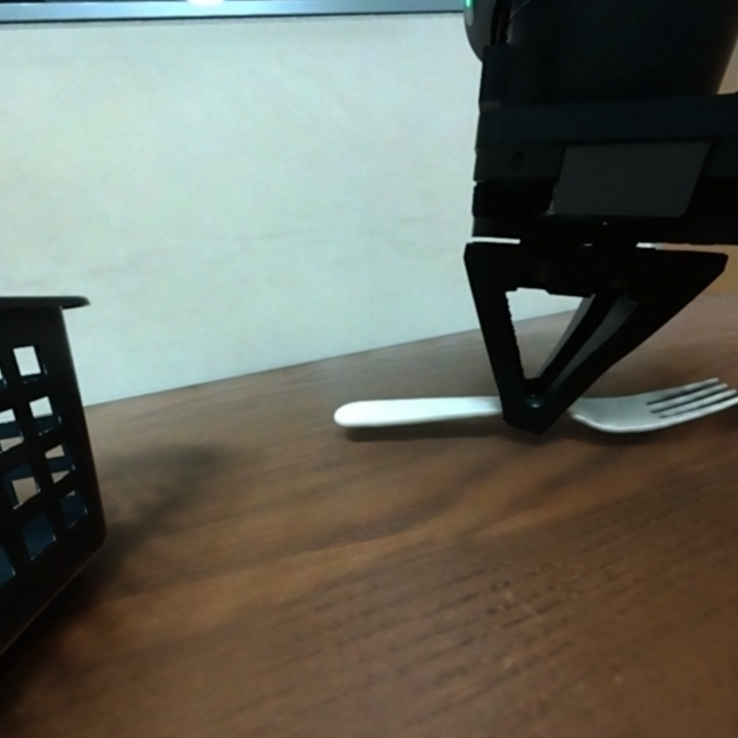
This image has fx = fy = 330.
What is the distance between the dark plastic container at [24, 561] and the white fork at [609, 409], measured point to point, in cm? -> Approx. 20.1 centimeters
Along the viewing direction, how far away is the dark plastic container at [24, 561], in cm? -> Approx. 8.6 centimeters
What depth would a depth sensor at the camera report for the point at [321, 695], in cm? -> Approx. 6.6 centimeters
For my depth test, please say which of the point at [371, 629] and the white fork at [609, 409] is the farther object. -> The white fork at [609, 409]
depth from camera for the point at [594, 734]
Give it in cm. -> Approx. 5.4 centimeters
